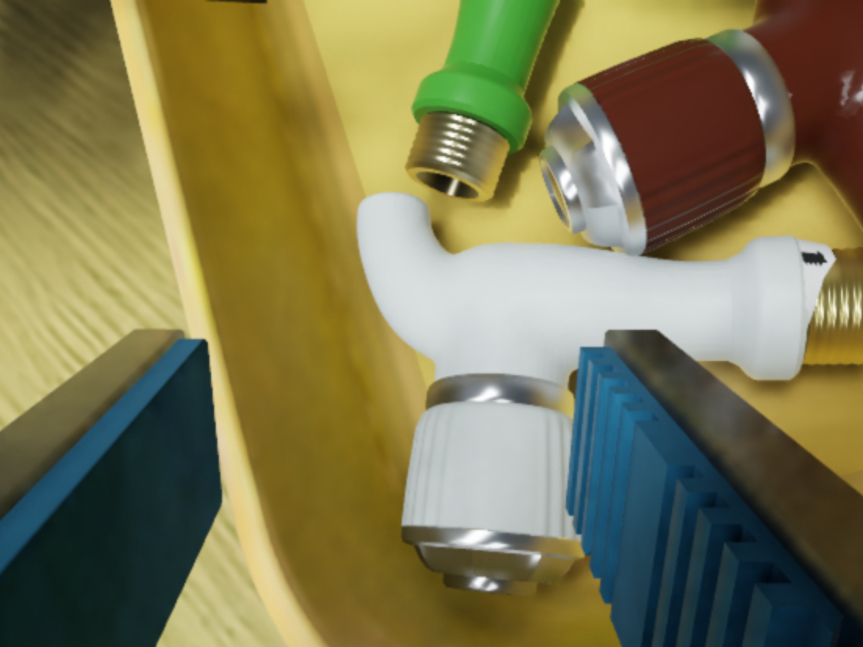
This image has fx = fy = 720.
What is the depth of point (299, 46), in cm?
19.6
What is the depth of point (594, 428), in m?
0.073
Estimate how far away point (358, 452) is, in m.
0.155
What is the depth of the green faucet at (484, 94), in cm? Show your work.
Actual size ≈ 2.3 cm
Opposite edges: (422, 80), (528, 104)
Size in pixels = √((528 − 422)² + (104 − 80)²) = 109 px
Distance from the camera = focal length × actual size ÷ size in pixels = 720 × 2.3 ÷ 109 = 15.2 cm
